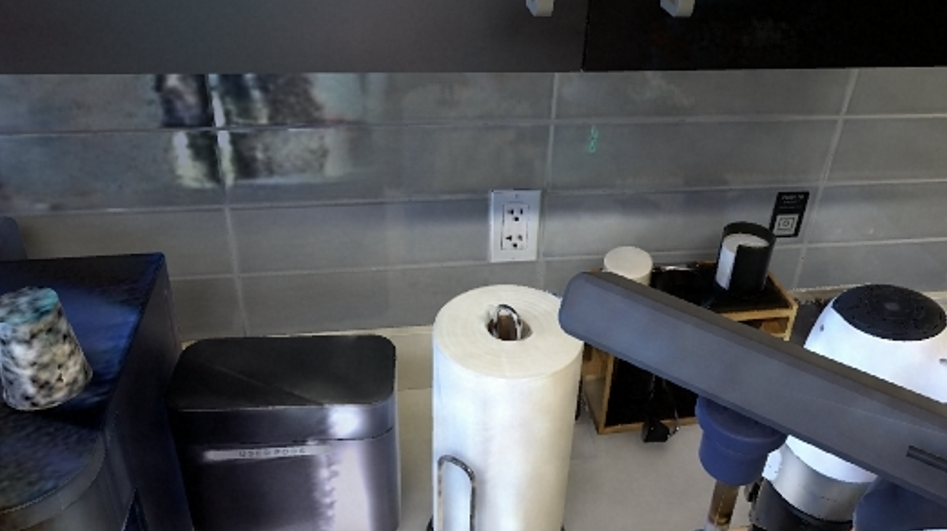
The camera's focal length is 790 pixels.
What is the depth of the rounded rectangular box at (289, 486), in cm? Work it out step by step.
Physical size ≈ 23.2 cm
Endpoints: (188, 504), (400, 468)
Size in pixels = √((400 − 188)² + (504 − 468)²) = 215 px
Depth = focal length × physical size / size in pixels = 790 × 23.2 / 215 = 85.2 cm
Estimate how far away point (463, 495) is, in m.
0.804
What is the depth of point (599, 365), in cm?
105.8
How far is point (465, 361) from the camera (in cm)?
73.0
